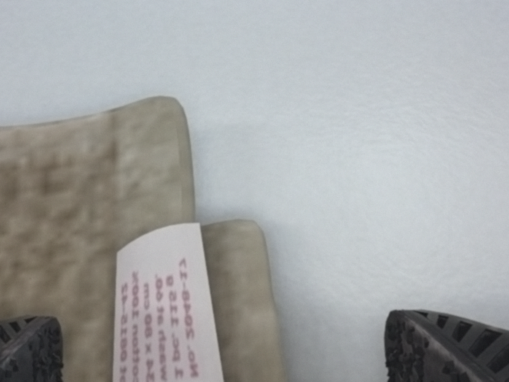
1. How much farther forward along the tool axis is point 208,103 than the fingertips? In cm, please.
6.8
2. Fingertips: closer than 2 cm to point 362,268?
No.
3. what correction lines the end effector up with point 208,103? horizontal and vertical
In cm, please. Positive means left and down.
0.2, -2.3
